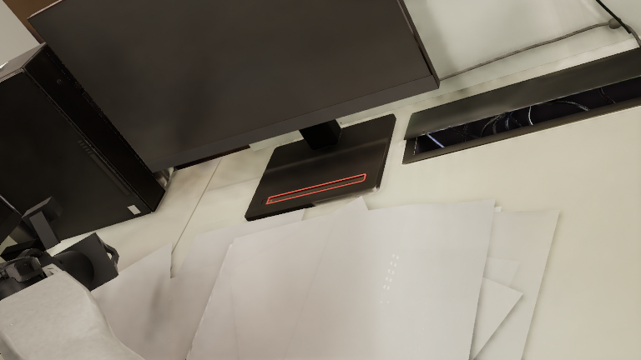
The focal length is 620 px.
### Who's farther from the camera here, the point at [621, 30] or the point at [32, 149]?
The point at [32, 149].

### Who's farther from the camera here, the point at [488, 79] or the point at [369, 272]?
The point at [488, 79].

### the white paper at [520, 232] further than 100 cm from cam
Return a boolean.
False

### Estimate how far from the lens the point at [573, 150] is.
72.2 cm.

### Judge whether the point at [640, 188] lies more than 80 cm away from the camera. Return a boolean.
False

